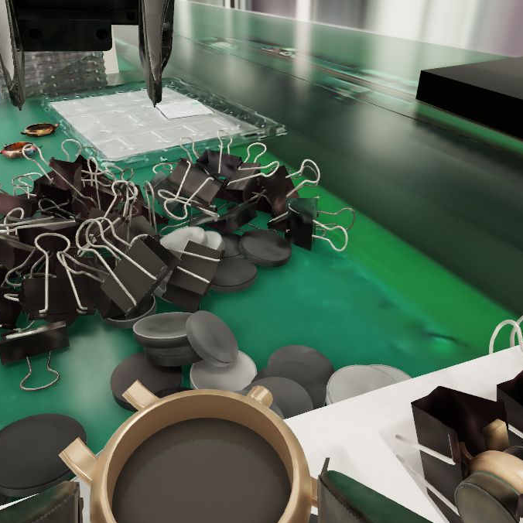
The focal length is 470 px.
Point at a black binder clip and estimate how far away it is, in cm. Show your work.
Pixel: (195, 268)
Edges: (172, 303), (196, 242)
Size in the image = √((196 − 172)² + (303 − 242)²) = 66 px
True size ≈ 4.5 cm
Depth = focal length × true size ÷ size in the image = 470 × 4.5 ÷ 66 = 32.0 cm
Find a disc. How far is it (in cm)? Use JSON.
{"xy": [174, 329], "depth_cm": 27.4}
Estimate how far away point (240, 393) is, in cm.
23.0
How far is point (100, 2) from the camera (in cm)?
26.1
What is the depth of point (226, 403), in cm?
10.2
